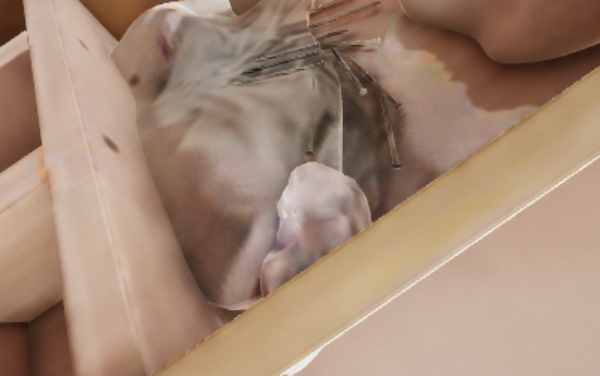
Going by depth from the camera, is pixel 23,282 the nearer one relative to pixel 123,193? No
Quick one: depth of pixel 172,143? About 0.120 metres
What's the spatial distance between pixel 100,231 and pixel 100,289? About 0.015 metres
What is the depth value of pixel 100,231? About 0.070 metres
